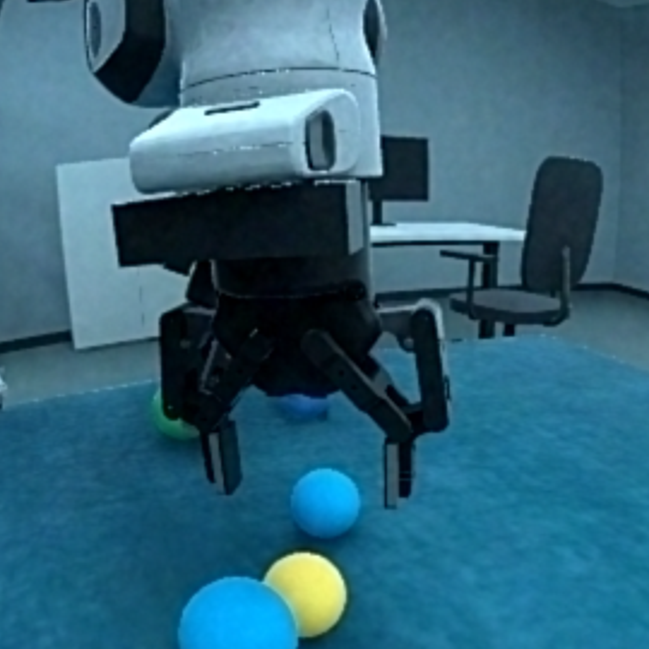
Question: Seen from the camera, which is farther off, the large blue ball at pixel column 253, row 633 or the small blue ball at pixel column 330, row 501?
Answer: the small blue ball

Question: depth of the surface at column 626, row 465
Answer: roughly 0.575 m

Question: The surface at column 241, row 195 is it farther from camera than the surface at column 25, row 532? Yes or no?
Answer: no

Question: how far between the large blue ball at pixel column 253, row 633 and the small blue ball at pixel column 330, row 501
Answer: roughly 0.163 m

Question: Give the depth of the surface at column 532, row 397 relative to the camera.
Answer: roughly 0.764 m

Question: Between the surface at column 241, row 195 and the surface at column 25, row 532, what's the distance?
Answer: roughly 0.378 m

